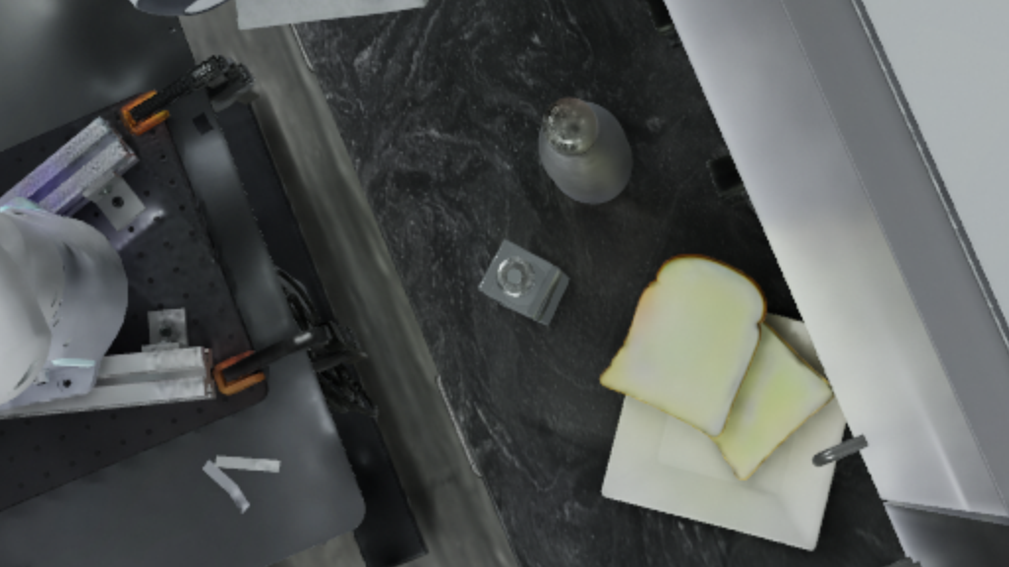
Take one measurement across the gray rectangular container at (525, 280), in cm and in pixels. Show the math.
Real size: about 4.5 cm
Opposite edges: (511, 308), (538, 258)
Size in pixels = sqrt((538 - 511)^2 + (308 - 258)^2) = 57 px
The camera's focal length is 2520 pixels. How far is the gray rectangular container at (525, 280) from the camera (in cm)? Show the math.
Distance from the camera = focal length * real size / size in pixels = 2520 * 4.5 / 57 = 198.9 cm
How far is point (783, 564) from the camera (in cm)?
209.5
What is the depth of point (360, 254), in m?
3.039
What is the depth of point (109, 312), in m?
2.209
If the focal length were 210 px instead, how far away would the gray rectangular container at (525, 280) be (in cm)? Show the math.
Distance from the camera = focal length * real size / size in pixels = 210 * 4.5 / 57 = 16.6 cm
